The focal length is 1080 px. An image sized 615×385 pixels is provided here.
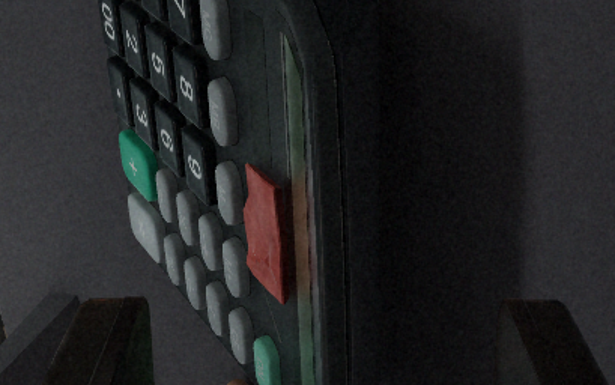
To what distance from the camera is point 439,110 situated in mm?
232

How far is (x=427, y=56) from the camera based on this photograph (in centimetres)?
22.9

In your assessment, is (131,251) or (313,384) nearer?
(313,384)

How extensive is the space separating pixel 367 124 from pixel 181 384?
0.206 metres

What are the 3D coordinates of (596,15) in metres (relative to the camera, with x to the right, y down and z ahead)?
(0.051, -0.031, 0.189)

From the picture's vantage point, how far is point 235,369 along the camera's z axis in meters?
0.360

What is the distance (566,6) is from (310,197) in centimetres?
5.8

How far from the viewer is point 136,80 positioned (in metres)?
0.299

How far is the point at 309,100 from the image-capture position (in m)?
0.185

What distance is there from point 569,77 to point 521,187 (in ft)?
0.096

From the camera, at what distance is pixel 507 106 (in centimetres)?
21.5

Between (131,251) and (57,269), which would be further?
(57,269)

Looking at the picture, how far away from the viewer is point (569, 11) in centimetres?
19.4

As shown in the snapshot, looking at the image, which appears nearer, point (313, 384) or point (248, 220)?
point (313, 384)

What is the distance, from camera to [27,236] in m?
0.486

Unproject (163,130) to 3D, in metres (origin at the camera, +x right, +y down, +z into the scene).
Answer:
(-0.038, -0.017, 0.288)

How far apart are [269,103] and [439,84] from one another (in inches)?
1.43
